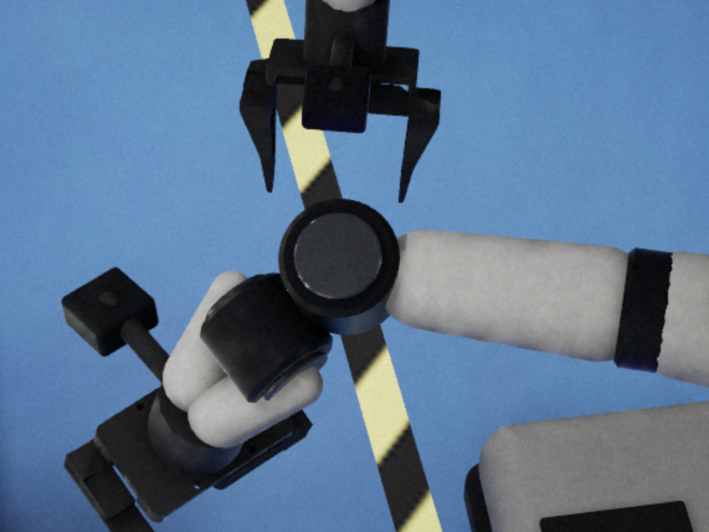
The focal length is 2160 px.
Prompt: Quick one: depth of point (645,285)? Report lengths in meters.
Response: 1.109 meters

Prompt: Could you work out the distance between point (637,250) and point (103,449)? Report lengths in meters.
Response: 0.331 meters

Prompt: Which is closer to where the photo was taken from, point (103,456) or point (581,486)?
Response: Point (103,456)

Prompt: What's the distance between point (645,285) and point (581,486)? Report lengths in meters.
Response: 1.109 meters

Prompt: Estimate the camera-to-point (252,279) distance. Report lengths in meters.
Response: 1.168 meters

